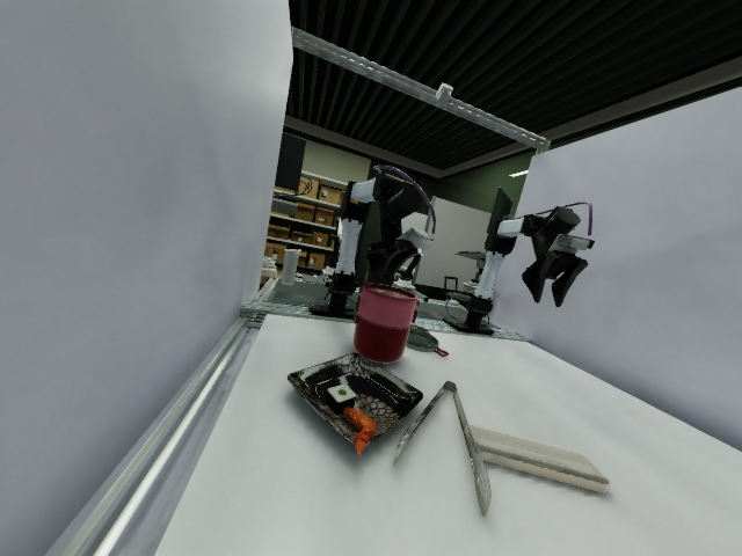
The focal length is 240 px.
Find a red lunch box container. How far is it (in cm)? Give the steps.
Location: (365, 337)
Endpoints: (353, 336), (405, 345)
Apparent size = sqrt((405 - 353)**2 + (345 - 336)**2) = 53 px
Real size ~ 13.5 cm
Depth = focal length * real size / apparent size = 240 * 13.5 / 53 = 61.1 cm
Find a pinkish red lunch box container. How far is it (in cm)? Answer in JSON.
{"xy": [400, 311], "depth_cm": 57.2}
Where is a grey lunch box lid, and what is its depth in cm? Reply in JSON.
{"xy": [415, 341], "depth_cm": 74.9}
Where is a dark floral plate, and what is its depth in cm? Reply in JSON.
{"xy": [378, 393], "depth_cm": 46.8}
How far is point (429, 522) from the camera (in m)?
0.268
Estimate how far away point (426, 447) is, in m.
0.371
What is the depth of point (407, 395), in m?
0.466
